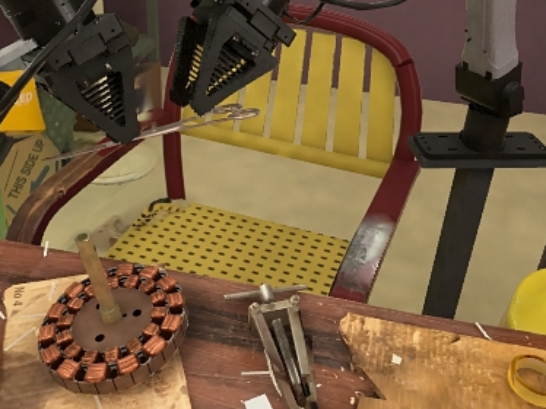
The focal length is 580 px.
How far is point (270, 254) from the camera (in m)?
1.105
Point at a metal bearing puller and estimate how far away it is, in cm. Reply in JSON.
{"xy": [260, 316], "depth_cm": 55.5}
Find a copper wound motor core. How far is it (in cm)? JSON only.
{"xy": [123, 341], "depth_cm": 51.1}
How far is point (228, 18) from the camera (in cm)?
47.0
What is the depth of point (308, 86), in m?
1.151
